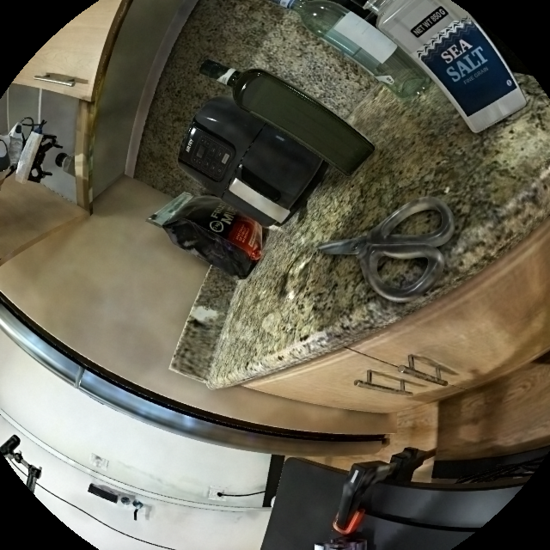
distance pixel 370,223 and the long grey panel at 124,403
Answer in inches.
Approx. 25.3 inches
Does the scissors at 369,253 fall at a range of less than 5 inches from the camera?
No
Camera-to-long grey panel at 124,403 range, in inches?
Approx. 16.2 inches
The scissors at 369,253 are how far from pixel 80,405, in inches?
Approx. 63.1 inches
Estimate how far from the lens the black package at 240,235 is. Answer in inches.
Approx. 24.3 inches
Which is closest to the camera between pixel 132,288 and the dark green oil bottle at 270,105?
The dark green oil bottle at 270,105
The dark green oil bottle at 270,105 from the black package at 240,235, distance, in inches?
Approx. 15.4 inches
